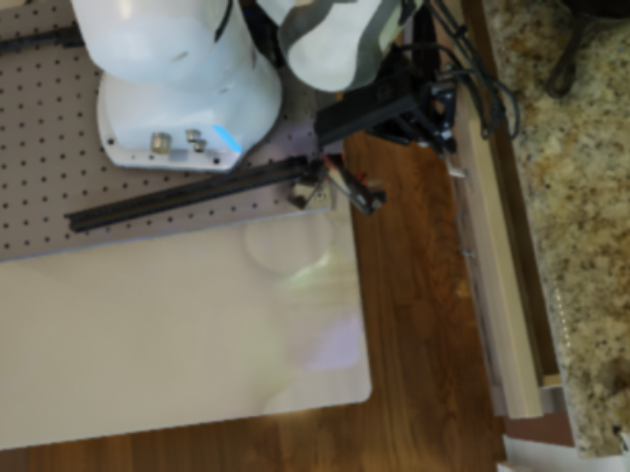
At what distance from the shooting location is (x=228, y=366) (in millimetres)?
864

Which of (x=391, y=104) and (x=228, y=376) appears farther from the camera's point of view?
(x=228, y=376)

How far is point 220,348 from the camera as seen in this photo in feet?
2.85

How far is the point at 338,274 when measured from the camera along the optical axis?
2.873 feet

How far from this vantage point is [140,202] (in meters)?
0.89

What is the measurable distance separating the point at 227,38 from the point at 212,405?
403 mm

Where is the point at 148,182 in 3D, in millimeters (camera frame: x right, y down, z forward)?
(-199, -64, 909)

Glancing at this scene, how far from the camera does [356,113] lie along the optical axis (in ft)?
2.70

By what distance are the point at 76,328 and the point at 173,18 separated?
1.580ft

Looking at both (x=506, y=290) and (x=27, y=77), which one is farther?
(x=27, y=77)

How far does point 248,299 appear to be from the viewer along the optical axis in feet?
2.89

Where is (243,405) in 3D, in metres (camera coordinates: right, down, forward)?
(-0.080, 0.189, 0.852)

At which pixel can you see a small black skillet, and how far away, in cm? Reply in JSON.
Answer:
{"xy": [609, 12], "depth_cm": 87.3}

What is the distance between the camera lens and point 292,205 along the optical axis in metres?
0.88

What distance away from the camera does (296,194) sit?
86.9 cm

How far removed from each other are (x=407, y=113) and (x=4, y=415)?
1.942 feet

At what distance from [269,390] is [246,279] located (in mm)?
130
